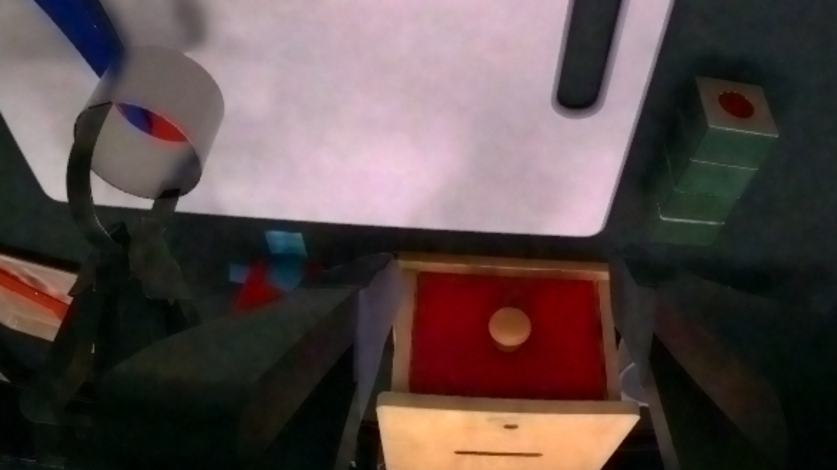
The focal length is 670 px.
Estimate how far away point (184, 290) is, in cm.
22.4
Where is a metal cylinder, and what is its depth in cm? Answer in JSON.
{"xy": [146, 167], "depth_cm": 26.1}
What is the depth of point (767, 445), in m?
0.07
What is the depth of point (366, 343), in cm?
12.0
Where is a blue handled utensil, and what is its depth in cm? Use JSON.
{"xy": [79, 16], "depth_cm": 25.7}
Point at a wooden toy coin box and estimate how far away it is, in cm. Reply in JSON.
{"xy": [524, 379], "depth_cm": 37.5}
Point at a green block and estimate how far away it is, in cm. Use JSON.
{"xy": [664, 190], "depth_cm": 33.3}
